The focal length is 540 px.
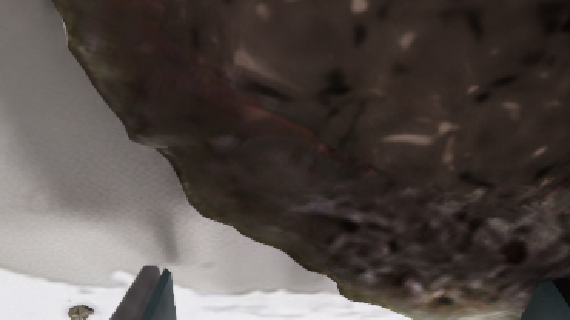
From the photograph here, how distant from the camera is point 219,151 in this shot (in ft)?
0.297

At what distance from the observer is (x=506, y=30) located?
0.237 ft

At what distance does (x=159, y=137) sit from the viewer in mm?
88

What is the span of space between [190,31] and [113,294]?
106 mm

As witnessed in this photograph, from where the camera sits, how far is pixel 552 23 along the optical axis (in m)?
0.071

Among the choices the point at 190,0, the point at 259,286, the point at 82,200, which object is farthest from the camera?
the point at 259,286

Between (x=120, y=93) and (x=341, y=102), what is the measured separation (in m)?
0.032

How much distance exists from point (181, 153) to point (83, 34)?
0.088 ft

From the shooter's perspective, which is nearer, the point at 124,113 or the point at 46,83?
the point at 124,113

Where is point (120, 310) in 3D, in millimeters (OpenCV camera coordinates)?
(-32, 29, 107)

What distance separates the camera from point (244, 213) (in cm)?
10.1

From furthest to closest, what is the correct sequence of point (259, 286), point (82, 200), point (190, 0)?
1. point (259, 286)
2. point (82, 200)
3. point (190, 0)

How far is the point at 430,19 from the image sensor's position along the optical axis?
0.071 m

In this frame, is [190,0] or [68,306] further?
[68,306]

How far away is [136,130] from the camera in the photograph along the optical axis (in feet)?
0.280

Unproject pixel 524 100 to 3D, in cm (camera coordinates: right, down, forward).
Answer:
(3.6, -0.9, 7.9)

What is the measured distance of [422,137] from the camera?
0.278 feet

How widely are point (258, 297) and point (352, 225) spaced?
0.064 m

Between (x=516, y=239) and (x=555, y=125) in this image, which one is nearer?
(x=555, y=125)

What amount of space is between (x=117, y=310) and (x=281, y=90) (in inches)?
2.27

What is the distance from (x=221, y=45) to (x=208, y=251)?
0.262ft

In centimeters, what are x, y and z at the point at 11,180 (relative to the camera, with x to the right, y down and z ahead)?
(-6.2, 0.5, 12.8)

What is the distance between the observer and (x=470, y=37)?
0.238 ft
